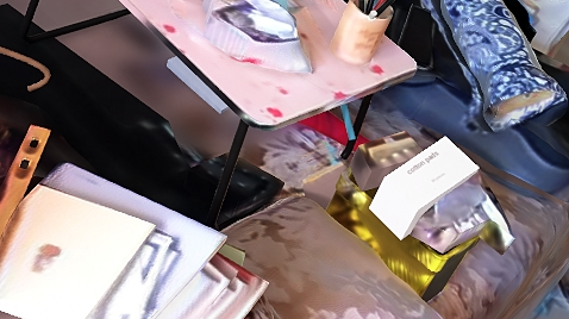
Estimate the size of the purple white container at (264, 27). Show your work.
Actual size ~ 18.9 cm
Edge pixels: (202, 3), (306, 55)
Apparent size = sqrt((306 - 202)**2 + (55 - 3)**2) = 116 px
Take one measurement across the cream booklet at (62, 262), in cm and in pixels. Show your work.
Actual size ~ 14.0 cm
Edge pixels: (0, 239), (116, 282)
Apparent size = sqrt((116 - 0)**2 + (282 - 239)**2) = 124 px
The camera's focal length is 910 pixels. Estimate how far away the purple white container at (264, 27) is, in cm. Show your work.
Depth = focal length * actual size / apparent size = 910 * 18.9 / 116 = 148.3 cm
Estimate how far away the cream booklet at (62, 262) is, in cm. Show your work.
Depth = focal length * actual size / apparent size = 910 * 14.0 / 124 = 102.7 cm
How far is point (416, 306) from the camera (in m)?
1.336
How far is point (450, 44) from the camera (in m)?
1.876
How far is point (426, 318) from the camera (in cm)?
132.5
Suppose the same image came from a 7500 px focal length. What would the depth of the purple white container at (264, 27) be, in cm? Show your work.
Depth = focal length * actual size / apparent size = 7500 * 18.9 / 116 = 1222.0 cm
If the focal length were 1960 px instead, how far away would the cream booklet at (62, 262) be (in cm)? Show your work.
Depth = focal length * actual size / apparent size = 1960 * 14.0 / 124 = 221.3 cm
